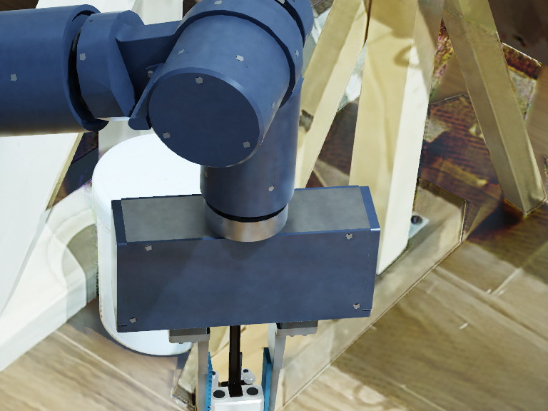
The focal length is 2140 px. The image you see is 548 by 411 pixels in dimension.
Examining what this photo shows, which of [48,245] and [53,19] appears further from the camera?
[48,245]

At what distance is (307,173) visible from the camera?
5.603ft

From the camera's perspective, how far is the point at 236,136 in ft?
3.73

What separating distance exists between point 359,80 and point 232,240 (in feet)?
2.64

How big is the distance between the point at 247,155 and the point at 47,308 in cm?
68.1

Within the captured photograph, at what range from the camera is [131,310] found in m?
1.31

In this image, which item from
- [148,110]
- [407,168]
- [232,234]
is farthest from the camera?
[407,168]

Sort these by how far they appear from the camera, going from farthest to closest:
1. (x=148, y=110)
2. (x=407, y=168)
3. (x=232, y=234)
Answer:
(x=407, y=168) → (x=232, y=234) → (x=148, y=110)

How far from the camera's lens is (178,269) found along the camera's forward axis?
4.246 ft

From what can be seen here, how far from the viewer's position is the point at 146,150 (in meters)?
1.77

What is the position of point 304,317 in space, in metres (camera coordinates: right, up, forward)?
(0.019, -0.070, 1.336)

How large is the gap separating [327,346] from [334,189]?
473mm

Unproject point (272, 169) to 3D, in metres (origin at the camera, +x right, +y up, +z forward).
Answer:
(-0.001, 0.021, 1.246)

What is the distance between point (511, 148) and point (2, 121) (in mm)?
745

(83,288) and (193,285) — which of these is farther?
(83,288)

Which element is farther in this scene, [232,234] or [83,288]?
[83,288]

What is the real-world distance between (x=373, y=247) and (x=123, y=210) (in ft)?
0.51

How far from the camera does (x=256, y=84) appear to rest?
1.13 meters

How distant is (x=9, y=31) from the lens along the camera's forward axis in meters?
1.20

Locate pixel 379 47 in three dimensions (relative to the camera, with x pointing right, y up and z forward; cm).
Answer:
(8.2, 12.3, 166.9)

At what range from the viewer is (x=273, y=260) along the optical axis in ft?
4.27

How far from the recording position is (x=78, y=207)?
6.169 ft

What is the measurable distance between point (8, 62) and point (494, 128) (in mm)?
727
